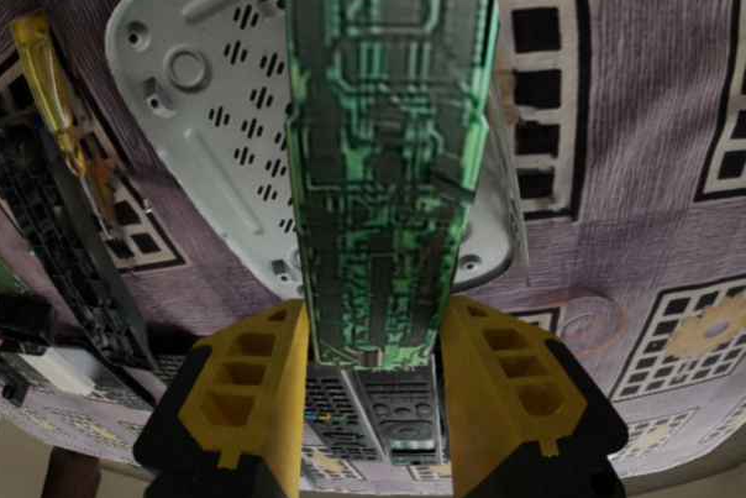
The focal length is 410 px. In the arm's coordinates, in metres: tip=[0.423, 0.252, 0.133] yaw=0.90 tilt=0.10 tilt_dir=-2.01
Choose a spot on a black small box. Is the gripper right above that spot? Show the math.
Black small box: at (14, 325)
Going straight down, the gripper lands at: (383, 214)
Error right in the image ≈ -0.274 m
Error up in the image ≈ -0.105 m
Image right, in the arm's axes = (cos(yaw), sin(yaw)) = (cos(0.90), sin(0.90)) = (0.622, 0.783)
Image up, in the arm's axes = (-sin(yaw), cos(yaw)) = (-0.783, 0.622)
Move = error right · image right + error up · image up = -0.274 · (0.622, 0.783) + (-0.105) · (-0.783, 0.622) = (-0.088, -0.280) m
Goal = tip + move = (0.423, 0.252) + (-0.088, -0.280) = (0.335, -0.028) m
Distance to move = √((-0.088)² + (-0.280)²) = 0.294 m
Lined up (within 0.02 m)? 0.294 ≥ 0.02, so no
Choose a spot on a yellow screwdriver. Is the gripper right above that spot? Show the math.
Yellow screwdriver: at (33, 48)
Going straight down, the gripper lands at: (383, 214)
Error right in the image ≈ -0.131 m
Error up in the image ≈ 0.082 m
Image right, in the arm's axes = (cos(yaw), sin(yaw)) = (cos(0.90), sin(0.90)) = (0.622, 0.783)
Image up, in the arm's axes = (-sin(yaw), cos(yaw)) = (-0.783, 0.622)
Move = error right · image right + error up · image up = -0.131 · (0.622, 0.783) + 0.082 · (-0.783, 0.622) = (-0.146, -0.052) m
Goal = tip + move = (0.423, 0.252) + (-0.146, -0.052) = (0.277, 0.200) m
Distance to move = √((-0.146)² + (-0.052)²) = 0.155 m
Lined up (within 0.02 m)? 0.155 ≥ 0.02, so no
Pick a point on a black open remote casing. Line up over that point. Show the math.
Black open remote casing: at (124, 339)
Going straight down, the gripper lands at: (383, 214)
Error right in the image ≈ -0.161 m
Error up in the image ≈ -0.104 m
Image right, in the arm's axes = (cos(yaw), sin(yaw)) = (cos(0.90), sin(0.90)) = (0.622, 0.783)
Image up, in the arm's axes = (-sin(yaw), cos(yaw)) = (-0.783, 0.622)
Move = error right · image right + error up · image up = -0.161 · (0.622, 0.783) + (-0.104) · (-0.783, 0.622) = (-0.019, -0.191) m
Goal = tip + move = (0.423, 0.252) + (-0.019, -0.191) = (0.404, 0.061) m
Distance to move = √((-0.019)² + (-0.191)²) = 0.192 m
Lined up before the move (within 0.02 m)? 0.192 ≥ 0.02, so no
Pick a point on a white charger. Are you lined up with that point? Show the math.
White charger: at (50, 357)
Going straight down, the gripper lands at: (383, 214)
Error right in the image ≈ -0.272 m
Error up in the image ≈ -0.156 m
Image right, in the arm's axes = (cos(yaw), sin(yaw)) = (cos(0.90), sin(0.90)) = (0.622, 0.783)
Image up, in the arm's axes = (-sin(yaw), cos(yaw)) = (-0.783, 0.622)
Move = error right · image right + error up · image up = -0.272 · (0.622, 0.783) + (-0.156) · (-0.783, 0.622) = (-0.047, -0.310) m
Goal = tip + move = (0.423, 0.252) + (-0.047, -0.310) = (0.376, -0.058) m
Distance to move = √((-0.047)² + (-0.310)²) = 0.314 m
Lined up (within 0.02 m)? 0.314 ≥ 0.02, so no
